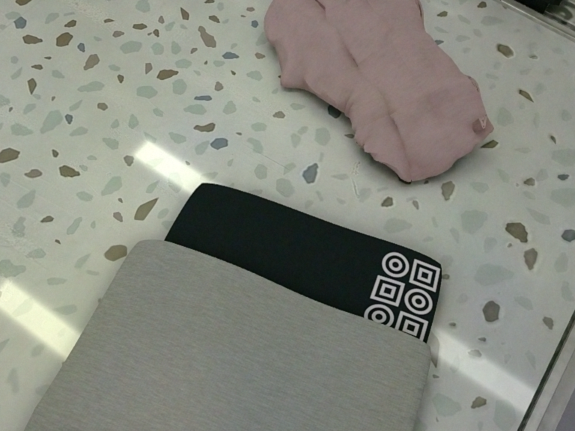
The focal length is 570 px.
What depth does the camera see the point at (443, 28) at? Reply in plain English. -> Along the camera's viewing axis, the point at (443, 28) is 60.6 cm out.
Figure out whether the point at (375, 329) or the pink cloth at (448, 114) is nearer the camera. Reply in plain English. -> Depth-wise, of the pink cloth at (448, 114) and the point at (375, 329), the nearer is the point at (375, 329).
depth from camera for the point at (36, 233)
Reply in plain English. -> The camera is separated from the point at (36, 233) by 49.1 cm.
Give me the range from the camera to the point at (104, 54). Reply in plain English. -> In camera coordinates, the point at (104, 54) has a depth of 57.6 cm.
